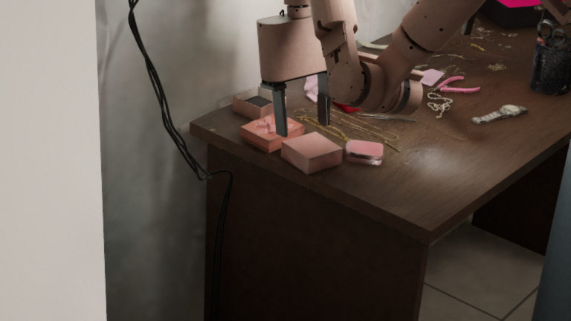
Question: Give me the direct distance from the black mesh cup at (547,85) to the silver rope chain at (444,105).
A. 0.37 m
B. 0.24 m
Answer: B

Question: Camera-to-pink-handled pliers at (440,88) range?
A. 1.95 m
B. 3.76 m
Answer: A

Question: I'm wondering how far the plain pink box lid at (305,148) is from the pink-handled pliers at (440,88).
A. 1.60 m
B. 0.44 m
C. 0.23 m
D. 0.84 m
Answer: B

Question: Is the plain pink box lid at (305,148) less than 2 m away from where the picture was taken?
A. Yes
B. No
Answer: A

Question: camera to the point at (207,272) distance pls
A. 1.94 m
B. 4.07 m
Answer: A

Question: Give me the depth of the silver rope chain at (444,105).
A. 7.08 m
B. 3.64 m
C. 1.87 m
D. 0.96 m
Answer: C

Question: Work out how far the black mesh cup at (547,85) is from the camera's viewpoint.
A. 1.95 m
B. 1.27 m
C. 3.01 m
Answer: A

